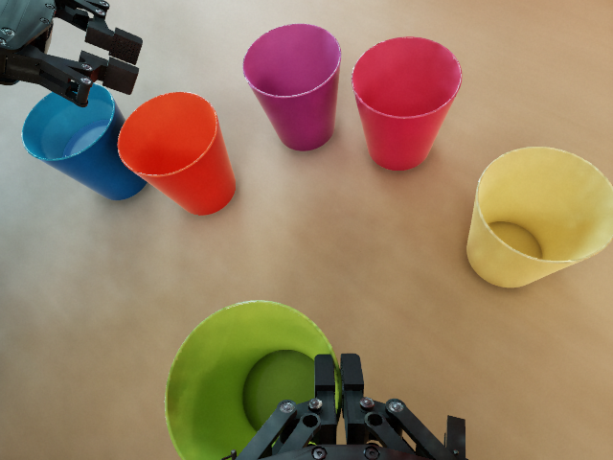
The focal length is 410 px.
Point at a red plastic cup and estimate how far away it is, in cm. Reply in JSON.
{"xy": [161, 154], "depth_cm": 34.1}
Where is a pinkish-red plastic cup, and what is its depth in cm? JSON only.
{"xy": [392, 83], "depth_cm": 33.3}
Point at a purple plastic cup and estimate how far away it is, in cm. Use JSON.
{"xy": [278, 61], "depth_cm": 34.5}
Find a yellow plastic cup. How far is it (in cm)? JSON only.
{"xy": [571, 198], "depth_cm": 26.0}
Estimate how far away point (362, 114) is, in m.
0.297
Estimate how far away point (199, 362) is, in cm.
19.5
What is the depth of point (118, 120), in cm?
31.6
